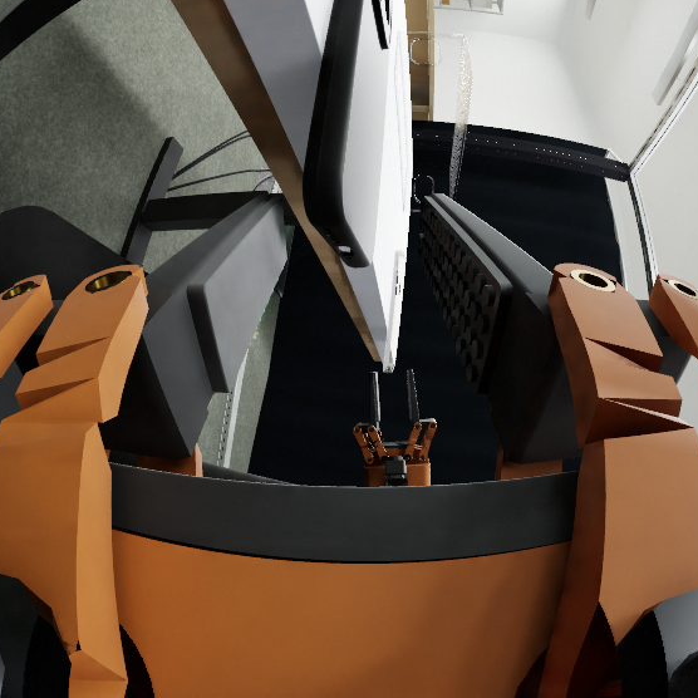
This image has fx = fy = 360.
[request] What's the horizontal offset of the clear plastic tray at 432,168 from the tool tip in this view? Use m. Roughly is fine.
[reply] right by 0.10 metres
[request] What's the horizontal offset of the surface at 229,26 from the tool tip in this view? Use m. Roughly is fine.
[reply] left by 0.04 metres
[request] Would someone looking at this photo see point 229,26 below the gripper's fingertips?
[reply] no
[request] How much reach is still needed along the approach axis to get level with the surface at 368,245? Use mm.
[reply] 31 millimetres
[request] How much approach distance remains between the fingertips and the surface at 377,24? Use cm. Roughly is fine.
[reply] 6 centimetres
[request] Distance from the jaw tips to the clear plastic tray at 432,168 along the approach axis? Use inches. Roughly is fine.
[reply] 14 inches
